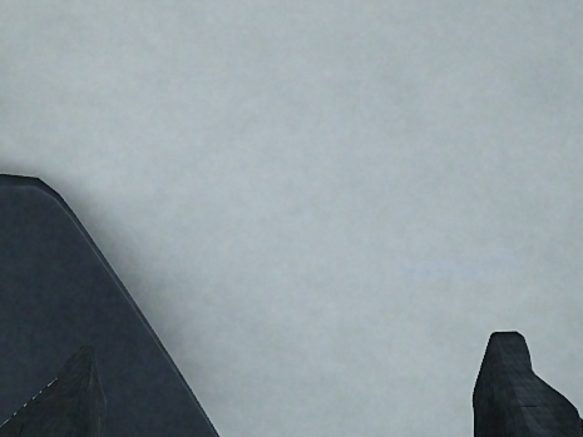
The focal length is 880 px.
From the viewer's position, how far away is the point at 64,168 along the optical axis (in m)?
0.194

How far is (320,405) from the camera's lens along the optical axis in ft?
0.837

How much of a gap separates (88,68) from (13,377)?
0.276ft

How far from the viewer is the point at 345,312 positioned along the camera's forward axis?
0.748ft

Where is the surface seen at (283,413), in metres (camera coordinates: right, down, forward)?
(-0.002, 0.057, 0.258)

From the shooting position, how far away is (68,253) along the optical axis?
0.199 metres

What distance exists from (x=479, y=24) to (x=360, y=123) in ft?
0.104

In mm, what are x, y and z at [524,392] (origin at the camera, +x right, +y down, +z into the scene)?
(26, 20, 101)

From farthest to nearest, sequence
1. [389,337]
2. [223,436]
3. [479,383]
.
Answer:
1. [223,436]
2. [389,337]
3. [479,383]

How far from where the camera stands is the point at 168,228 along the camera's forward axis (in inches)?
8.15

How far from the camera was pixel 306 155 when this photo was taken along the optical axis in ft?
0.633

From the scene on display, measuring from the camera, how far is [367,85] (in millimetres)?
181

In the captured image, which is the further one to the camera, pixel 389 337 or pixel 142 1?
pixel 389 337

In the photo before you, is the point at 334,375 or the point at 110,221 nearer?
the point at 110,221

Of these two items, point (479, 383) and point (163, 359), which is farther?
point (163, 359)

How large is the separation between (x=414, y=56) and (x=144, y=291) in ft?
0.299

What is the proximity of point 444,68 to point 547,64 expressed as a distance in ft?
0.067

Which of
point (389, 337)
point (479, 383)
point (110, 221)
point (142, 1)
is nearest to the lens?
point (479, 383)

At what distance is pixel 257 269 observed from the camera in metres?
0.217

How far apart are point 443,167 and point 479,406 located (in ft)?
0.303

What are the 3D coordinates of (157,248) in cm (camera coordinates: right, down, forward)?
(-3.2, 0.7, 21.2)

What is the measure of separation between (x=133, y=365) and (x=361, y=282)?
2.33 inches

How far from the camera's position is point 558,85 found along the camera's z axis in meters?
0.182
